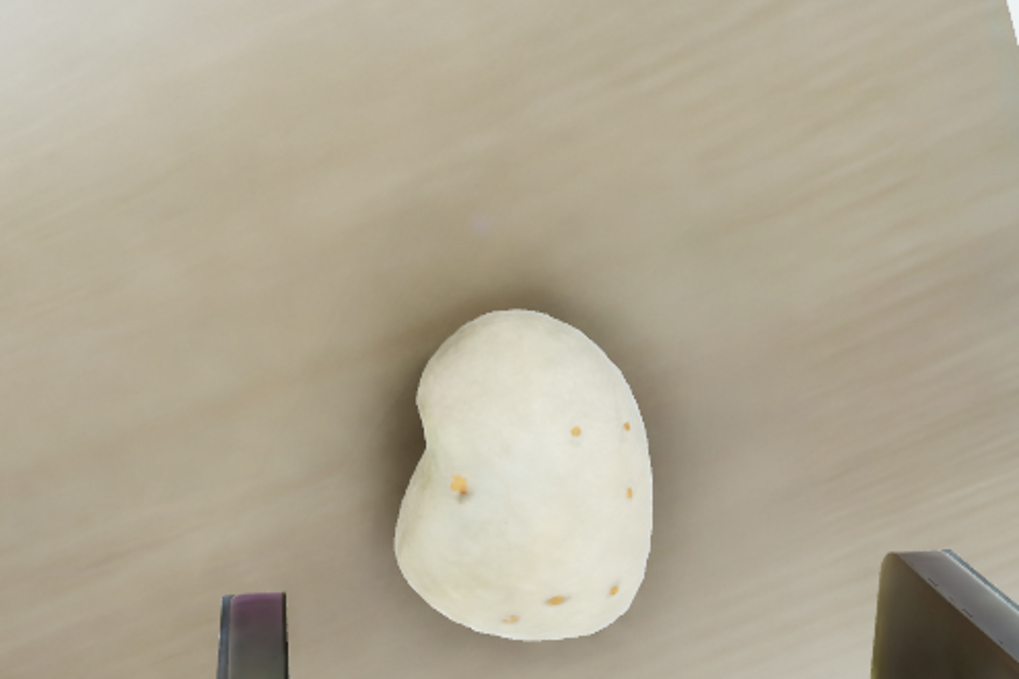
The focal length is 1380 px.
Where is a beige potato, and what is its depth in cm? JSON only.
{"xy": [493, 505], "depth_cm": 20.9}
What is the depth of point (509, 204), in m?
0.226
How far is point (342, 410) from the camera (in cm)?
23.7
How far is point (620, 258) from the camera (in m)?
0.230
